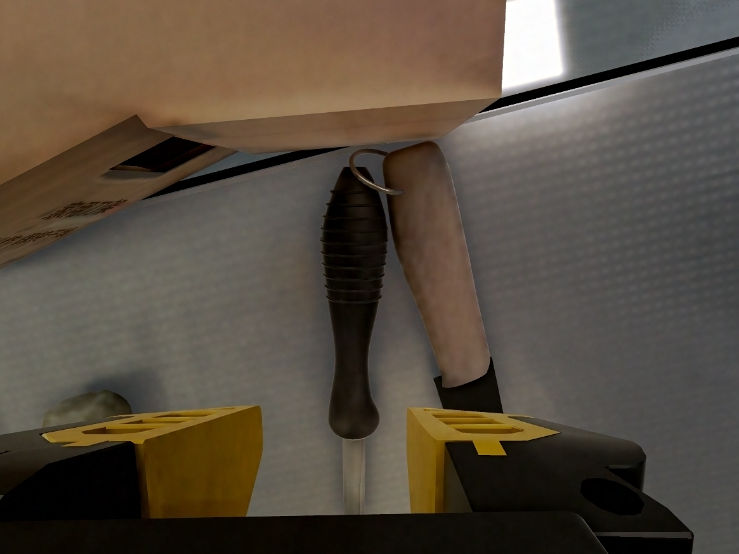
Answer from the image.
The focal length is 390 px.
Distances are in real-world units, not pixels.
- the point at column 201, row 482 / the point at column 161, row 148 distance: 8.9 cm.
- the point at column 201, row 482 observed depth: 7.1 cm.
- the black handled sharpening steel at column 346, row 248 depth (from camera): 13.2 cm.
